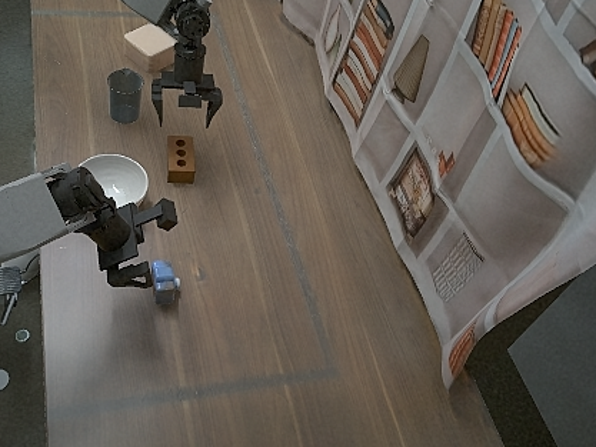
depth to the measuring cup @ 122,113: 139 cm
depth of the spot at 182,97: 118 cm
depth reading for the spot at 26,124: 251 cm
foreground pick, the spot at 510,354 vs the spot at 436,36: The spot at 436,36
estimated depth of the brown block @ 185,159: 135 cm
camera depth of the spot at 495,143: 103 cm
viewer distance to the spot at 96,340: 110 cm
